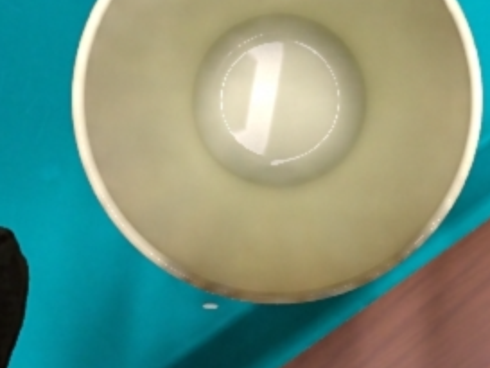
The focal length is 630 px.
Operator: Can you confirm the point at (437, 149) lies to the right of the end effector? (yes/no)
Robot: yes
Operator: Which way is the pale green cup at (289, 169) from the fingertips, left or right, and how far, in mm?
Robot: 2 mm to the left
Operator: Going 180 mm along the direction the fingers point: short of the pale green cup at (289, 169) still? (yes/no)
Robot: no
Operator: Determine the axial distance between the fingertips and the point at (437, 149). In mm, please.
Robot: 31 mm
